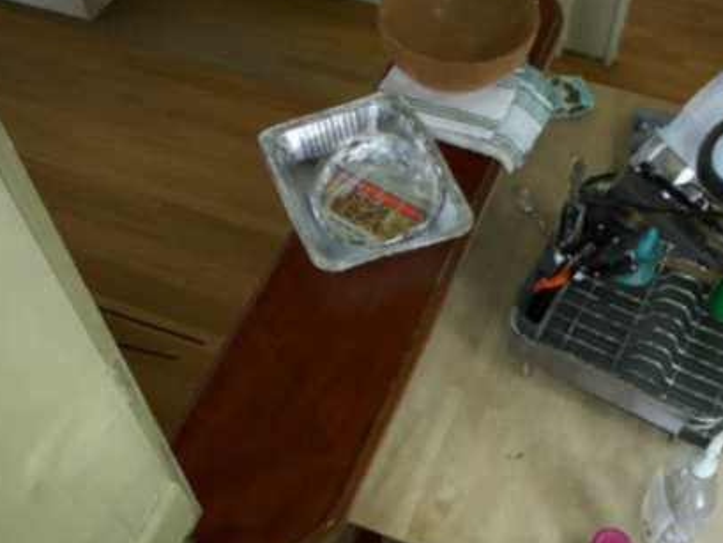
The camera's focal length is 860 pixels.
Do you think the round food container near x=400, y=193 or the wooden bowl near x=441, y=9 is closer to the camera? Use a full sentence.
Out of the round food container near x=400, y=193 and the wooden bowl near x=441, y=9, closest to the camera is the round food container.

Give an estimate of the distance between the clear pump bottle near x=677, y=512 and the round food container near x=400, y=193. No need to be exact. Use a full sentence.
A string stretched from the clear pump bottle near x=677, y=512 to the round food container near x=400, y=193 would measure 0.6 meters.

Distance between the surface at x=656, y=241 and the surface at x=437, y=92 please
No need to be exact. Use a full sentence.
Taking depth into account, the surface at x=656, y=241 and the surface at x=437, y=92 are 0.5 meters apart.

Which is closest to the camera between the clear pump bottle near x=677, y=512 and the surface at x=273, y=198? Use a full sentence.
The nearer to the camera, of the clear pump bottle near x=677, y=512 and the surface at x=273, y=198, is the clear pump bottle near x=677, y=512.

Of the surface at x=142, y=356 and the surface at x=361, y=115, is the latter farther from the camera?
no

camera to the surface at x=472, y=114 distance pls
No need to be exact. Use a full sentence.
From the viewpoint of this photo, the surface at x=472, y=114 is 1.5 meters away.

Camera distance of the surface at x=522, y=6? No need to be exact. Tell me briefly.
The surface at x=522, y=6 sits 1.5 meters from the camera.

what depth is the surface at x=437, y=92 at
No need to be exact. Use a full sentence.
Relative to the camera, the surface at x=437, y=92 sits at a depth of 1.5 meters.

